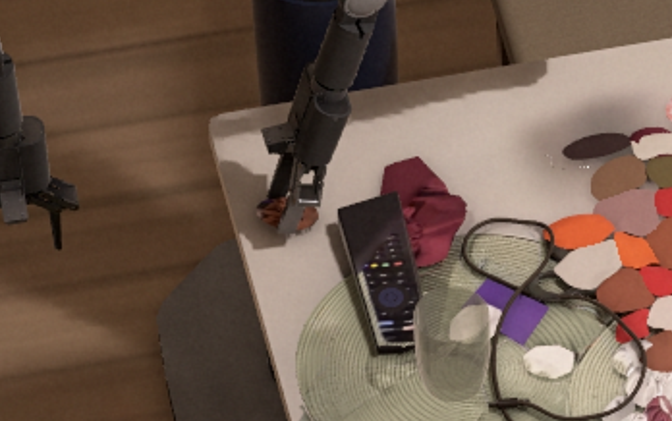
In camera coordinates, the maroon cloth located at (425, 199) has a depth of 4.50 metres.
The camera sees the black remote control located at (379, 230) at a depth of 4.45 metres.
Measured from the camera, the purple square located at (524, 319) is 4.38 metres away.
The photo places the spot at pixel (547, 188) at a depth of 4.52 metres.
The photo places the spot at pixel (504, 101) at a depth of 4.62 metres.
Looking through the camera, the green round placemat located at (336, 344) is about 4.37 metres away.
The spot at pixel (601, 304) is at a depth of 4.37 metres.
